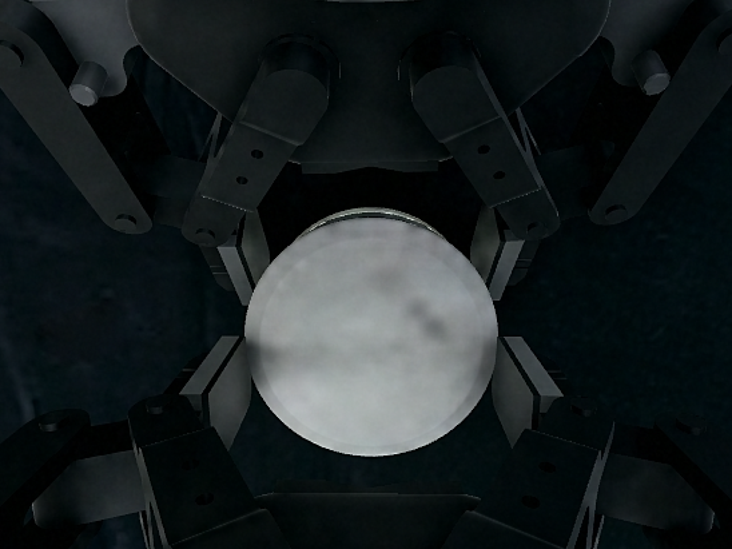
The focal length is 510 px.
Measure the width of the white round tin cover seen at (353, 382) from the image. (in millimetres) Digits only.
72
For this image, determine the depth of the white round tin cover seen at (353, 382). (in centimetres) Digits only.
14.7
